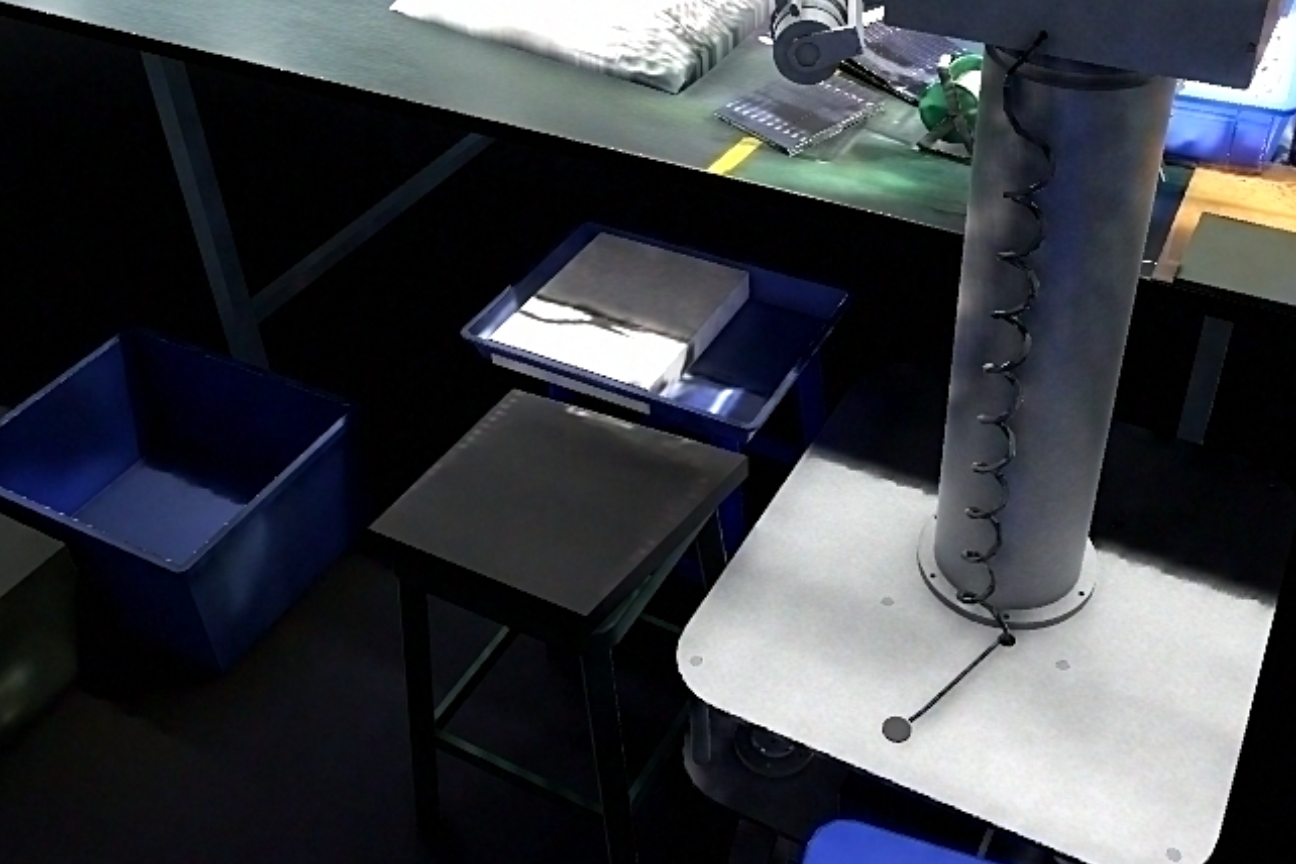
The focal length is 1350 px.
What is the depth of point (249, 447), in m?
2.21
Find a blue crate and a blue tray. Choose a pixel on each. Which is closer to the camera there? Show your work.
Blue crate: pixel (112, 453), depth ≈ 221.2 cm
Blue tray: pixel (776, 334), depth ≈ 170.9 cm
Depths: 170.9 < 221.2
Closer: blue tray
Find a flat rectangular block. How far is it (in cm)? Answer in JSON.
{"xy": [669, 303], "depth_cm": 170.2}
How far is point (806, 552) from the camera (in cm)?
148.5
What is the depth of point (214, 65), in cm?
184.3
